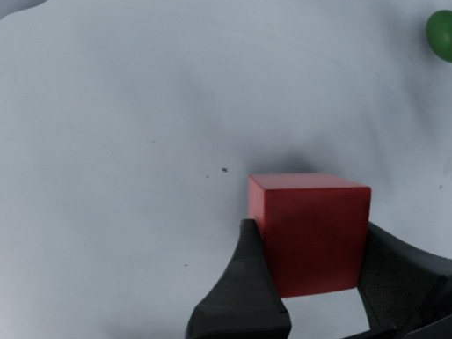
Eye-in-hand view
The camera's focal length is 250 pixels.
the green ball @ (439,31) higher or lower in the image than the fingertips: Higher.
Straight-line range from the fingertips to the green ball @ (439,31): 18.2 centimetres.
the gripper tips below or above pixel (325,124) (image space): Below.
